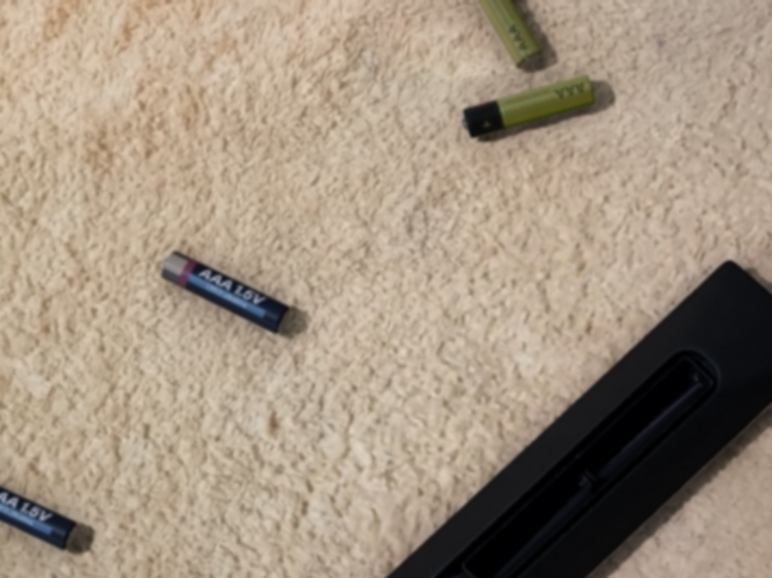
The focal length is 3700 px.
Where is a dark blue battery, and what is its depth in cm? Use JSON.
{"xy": [48, 522], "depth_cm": 118.8}
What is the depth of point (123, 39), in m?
1.24
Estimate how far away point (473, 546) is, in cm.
117.2
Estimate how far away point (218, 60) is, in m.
1.24
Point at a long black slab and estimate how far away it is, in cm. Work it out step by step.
Pixel: (594, 456)
Opposite edges: (529, 443), (623, 543)
Apparent span = √((623 − 529)² + (543 − 443)²) = 137 px
Real span ≈ 4.4 cm
Depth = focal length × real span ÷ apparent span = 3700 × 4.4 ÷ 137 = 118.8 cm
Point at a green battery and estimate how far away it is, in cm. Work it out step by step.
Pixel: (550, 96)
Opposite edges: (462, 125), (593, 88)
Apparent span = √((593 − 462)² + (125 − 88)²) = 136 px
Real span ≈ 4.4 cm
Depth = focal length × real span ÷ apparent span = 3700 × 4.4 ÷ 136 = 119.7 cm
